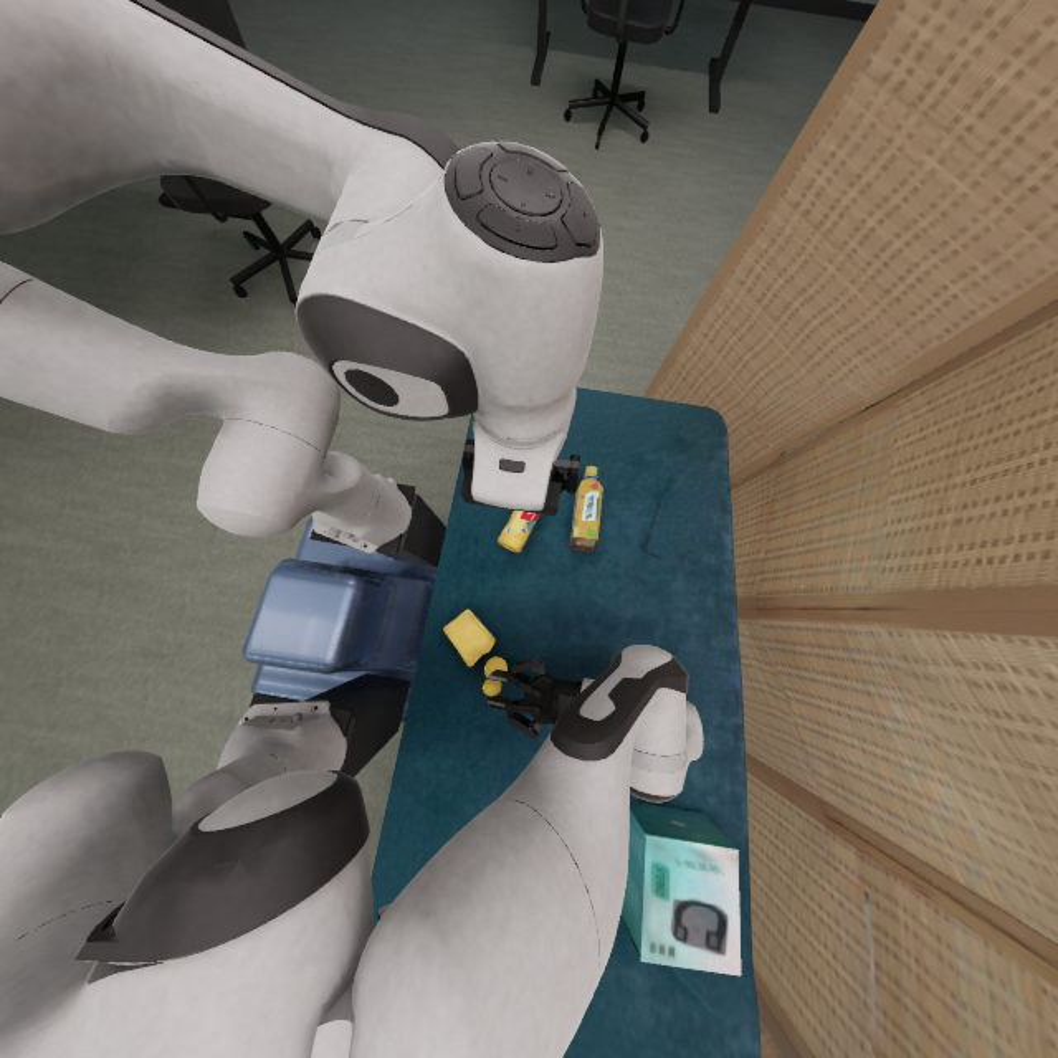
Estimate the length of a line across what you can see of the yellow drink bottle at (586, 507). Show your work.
Real size ≈ 18.7 cm
Endpoints: (583, 550), (590, 474)
Size in pixels = √((590 − 583)² + (550 − 474)²) = 76 px
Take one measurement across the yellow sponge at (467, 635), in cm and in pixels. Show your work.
Real size ≈ 9.7 cm
Endpoints: (454, 620), (484, 654)
Size in pixels = √((484 − 454)² + (654 − 620)²) = 45 px
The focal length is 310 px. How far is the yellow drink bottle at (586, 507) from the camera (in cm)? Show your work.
Distance from the camera = focal length × real size / size in pixels = 310 × 18.7 / 76 = 76.3 cm
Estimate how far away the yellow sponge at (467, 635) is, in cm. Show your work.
Distance from the camera = focal length × real size / size in pixels = 310 × 9.7 / 45 = 66.8 cm
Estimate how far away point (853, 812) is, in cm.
66.7
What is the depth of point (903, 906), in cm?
57.9
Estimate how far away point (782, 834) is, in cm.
82.8
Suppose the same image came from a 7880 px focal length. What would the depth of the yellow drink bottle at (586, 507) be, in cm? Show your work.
Distance from the camera = focal length × real size / size in pixels = 7880 × 18.7 / 76 = 1938.9 cm
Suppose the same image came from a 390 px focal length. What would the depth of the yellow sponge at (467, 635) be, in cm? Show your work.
Distance from the camera = focal length × real size / size in pixels = 390 × 9.7 / 45 = 84.1 cm
